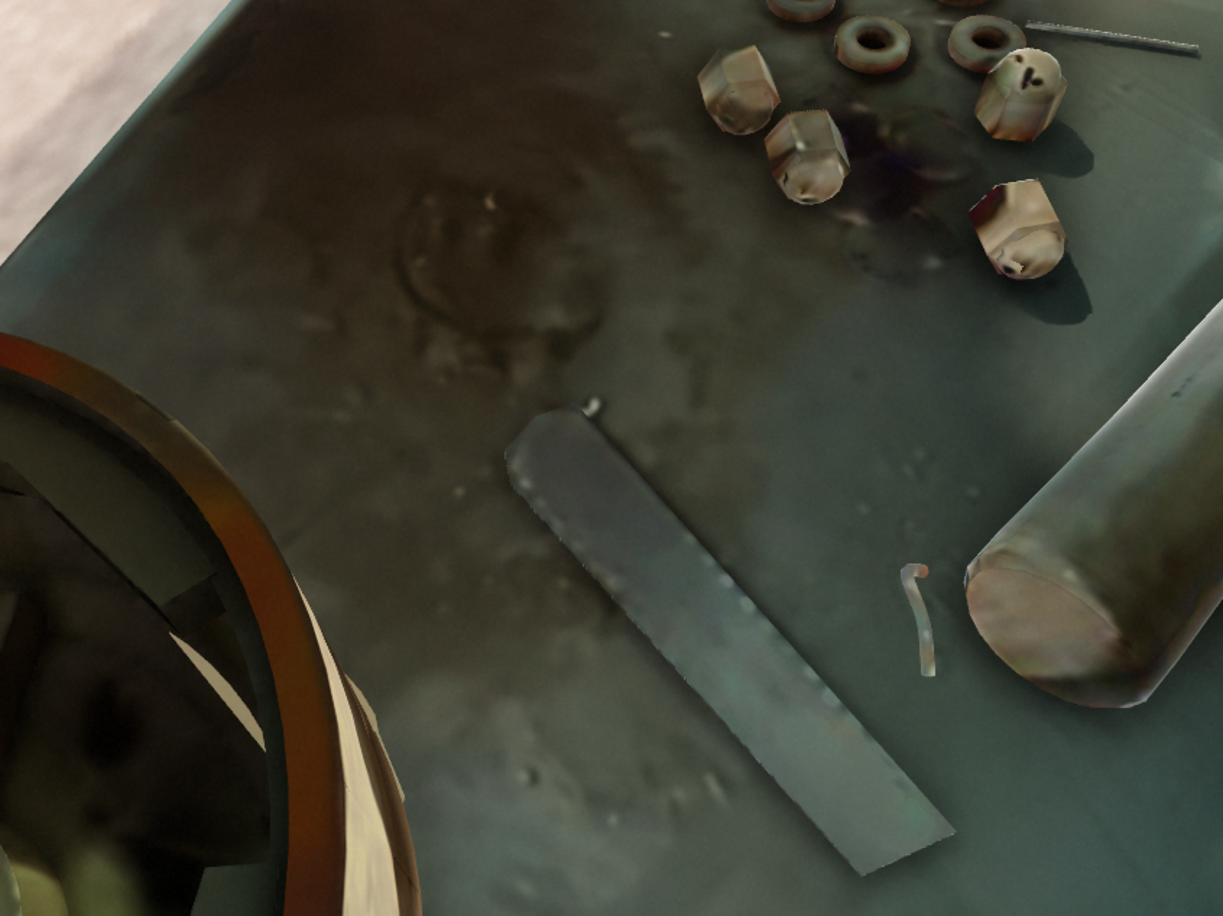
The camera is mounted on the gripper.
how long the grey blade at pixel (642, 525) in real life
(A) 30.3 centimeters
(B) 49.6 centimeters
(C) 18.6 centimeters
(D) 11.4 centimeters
D
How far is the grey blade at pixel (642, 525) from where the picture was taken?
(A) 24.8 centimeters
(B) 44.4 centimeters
A
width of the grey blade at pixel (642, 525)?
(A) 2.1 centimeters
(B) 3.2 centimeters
A
